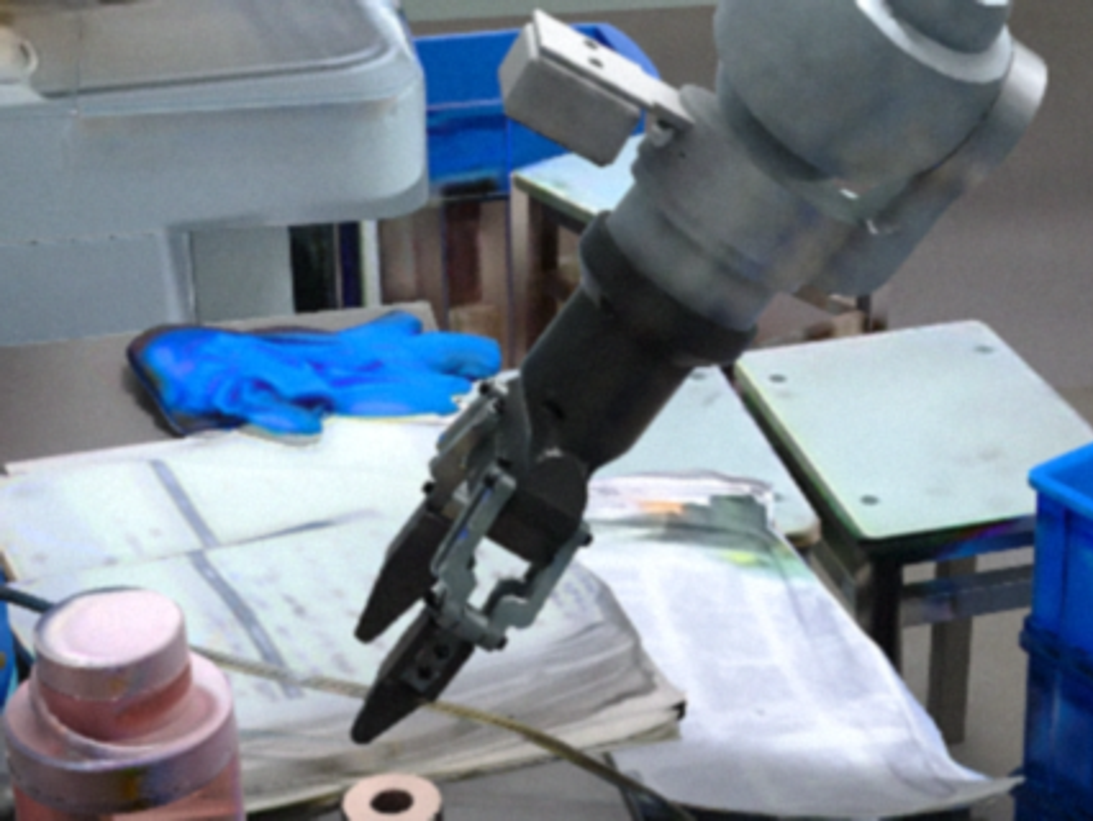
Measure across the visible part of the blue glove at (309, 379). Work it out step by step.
Real size ≈ 18.9 cm
Endpoints: (149, 390), (500, 367)
Size in pixels = √((500 − 149)² + (390 − 367)²) = 352 px
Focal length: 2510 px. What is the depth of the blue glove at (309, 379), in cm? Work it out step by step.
Depth = focal length × real size ÷ size in pixels = 2510 × 18.9 ÷ 352 = 134.8 cm
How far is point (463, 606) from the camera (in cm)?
84.2
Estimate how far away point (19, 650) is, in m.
1.101
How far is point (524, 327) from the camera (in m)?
2.754
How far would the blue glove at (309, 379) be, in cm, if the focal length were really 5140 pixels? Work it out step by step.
Depth = focal length × real size ÷ size in pixels = 5140 × 18.9 ÷ 352 = 276.0 cm
